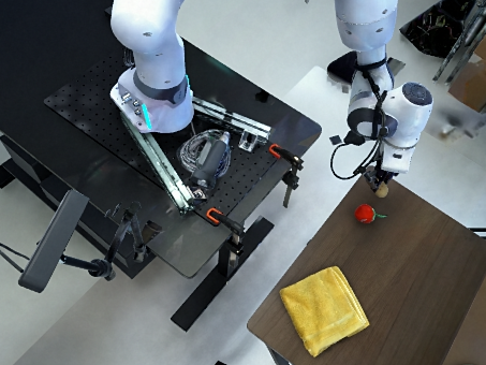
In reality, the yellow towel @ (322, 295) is 178 mm wide.
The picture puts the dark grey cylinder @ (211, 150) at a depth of 1074 mm.
